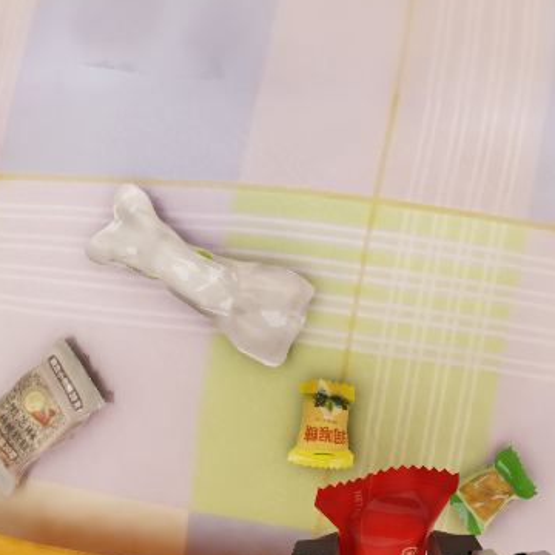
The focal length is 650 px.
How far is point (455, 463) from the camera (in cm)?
31.1
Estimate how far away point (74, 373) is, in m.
0.302
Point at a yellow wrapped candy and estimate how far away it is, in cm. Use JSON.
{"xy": [324, 417], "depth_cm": 30.1}
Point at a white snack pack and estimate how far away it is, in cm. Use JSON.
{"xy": [276, 296], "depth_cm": 30.3}
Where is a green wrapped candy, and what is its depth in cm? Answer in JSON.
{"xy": [477, 509], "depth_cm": 29.8}
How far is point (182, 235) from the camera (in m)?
0.311
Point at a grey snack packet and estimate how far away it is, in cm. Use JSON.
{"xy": [0, 432], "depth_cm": 30.0}
